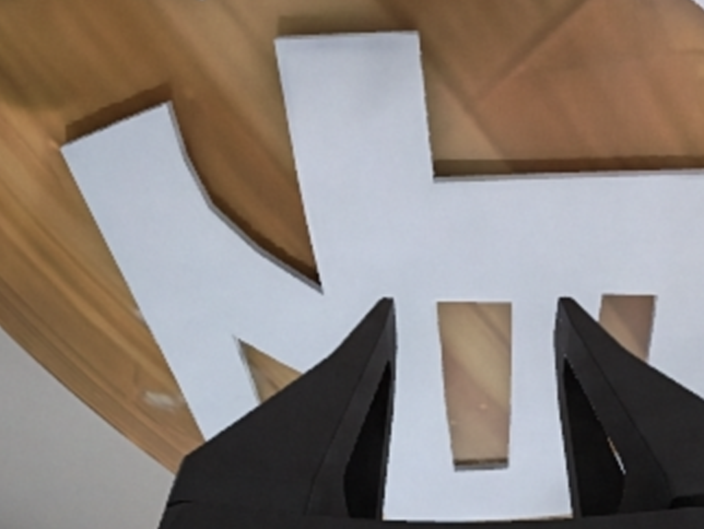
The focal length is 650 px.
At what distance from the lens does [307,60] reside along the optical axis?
153 millimetres

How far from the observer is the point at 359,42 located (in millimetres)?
148

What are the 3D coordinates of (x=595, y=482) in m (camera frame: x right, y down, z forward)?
(0.048, 0.046, 0.122)

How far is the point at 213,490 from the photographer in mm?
79

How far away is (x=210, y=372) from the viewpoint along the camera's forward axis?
229mm

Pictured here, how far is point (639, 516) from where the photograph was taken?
0.07m

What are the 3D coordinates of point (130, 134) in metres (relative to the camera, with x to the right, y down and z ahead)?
(-0.064, -0.035, 0.174)

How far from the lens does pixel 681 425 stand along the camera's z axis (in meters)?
0.08

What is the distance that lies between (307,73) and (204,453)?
101 millimetres

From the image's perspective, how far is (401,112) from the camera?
6.19 inches

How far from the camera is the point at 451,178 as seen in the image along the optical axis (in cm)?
16.9

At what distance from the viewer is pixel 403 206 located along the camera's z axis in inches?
6.86

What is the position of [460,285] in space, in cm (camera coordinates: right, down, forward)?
(3.2, 0.6, 18.8)

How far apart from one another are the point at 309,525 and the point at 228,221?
127mm
